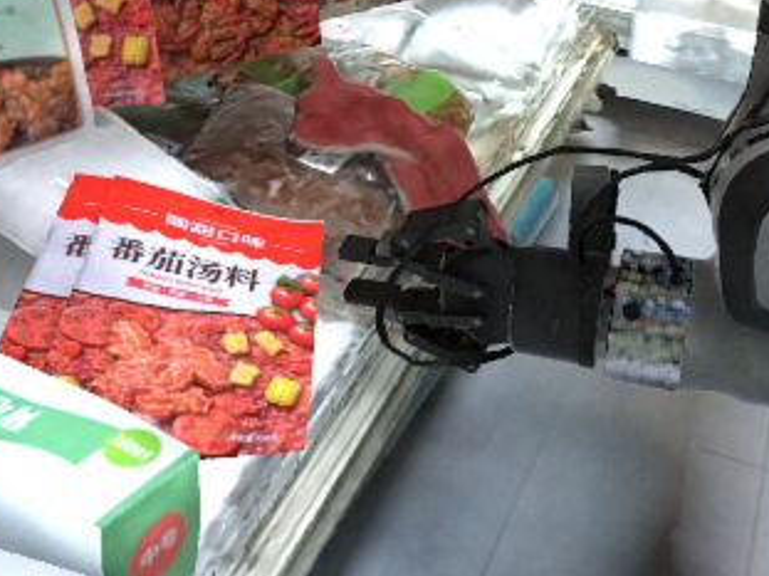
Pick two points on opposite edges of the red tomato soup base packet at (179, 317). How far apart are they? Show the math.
True size ~ 14.9 cm
Opposite edges: (72, 293), (313, 348)
Size in the image = sqrt((313 - 72)**2 + (348 - 293)**2) = 247 px
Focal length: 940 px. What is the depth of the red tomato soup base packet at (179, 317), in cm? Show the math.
Depth = focal length * true size / size in the image = 940 * 14.9 / 247 = 56.7 cm
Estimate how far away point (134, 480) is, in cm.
42.4
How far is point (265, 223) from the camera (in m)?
0.70
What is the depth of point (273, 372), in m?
0.57
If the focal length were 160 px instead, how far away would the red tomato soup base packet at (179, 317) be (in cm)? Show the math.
Depth = focal length * true size / size in the image = 160 * 14.9 / 247 = 9.7 cm
